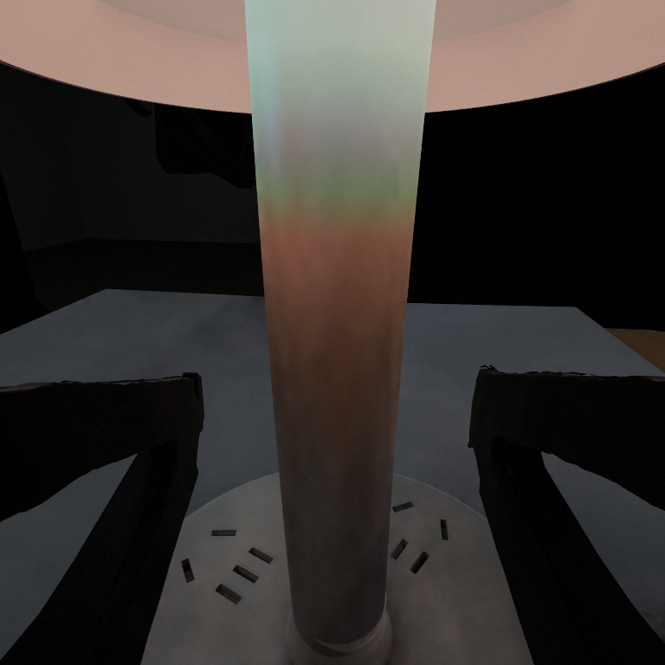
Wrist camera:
**Question:** Looking at this photo, would you say the surface at (519, 96) is nearer to the camera than the surface at (463, 367)?
**Answer:** Yes

**Question:** What's the depth to the surface at (599, 367)? Use centimeters. Leave out the unit.
**Answer:** 28.3

**Question:** Is the surface at (333, 439) nearer the camera than the surface at (159, 148) is?
**Answer:** Yes

**Question:** Tell me the distance from the viewpoint to the surface at (329, 521). Use centimeters. Leave out the unit.
**Answer:** 6.8

